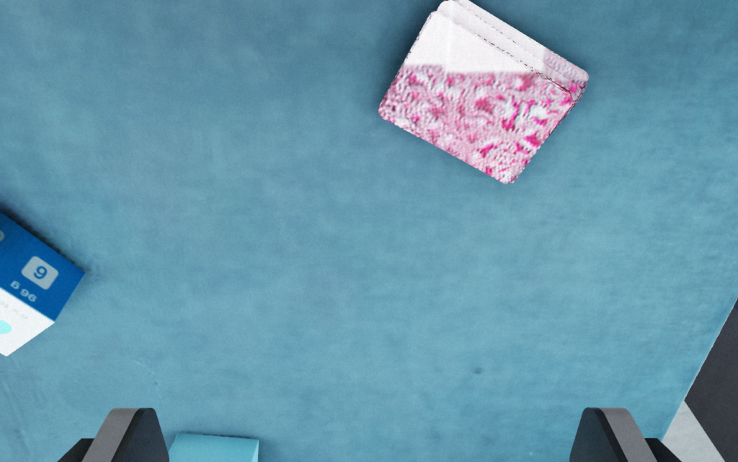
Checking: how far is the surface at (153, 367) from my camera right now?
390 millimeters.
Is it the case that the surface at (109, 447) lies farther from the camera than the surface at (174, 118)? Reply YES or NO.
NO.
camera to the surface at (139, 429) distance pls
95 millimeters.
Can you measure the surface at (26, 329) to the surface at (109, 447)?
275 millimeters.
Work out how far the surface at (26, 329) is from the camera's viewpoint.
310 millimeters.
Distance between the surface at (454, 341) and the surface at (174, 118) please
243 millimeters.
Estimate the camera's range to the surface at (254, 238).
331 millimeters.
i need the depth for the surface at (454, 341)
376 millimeters.
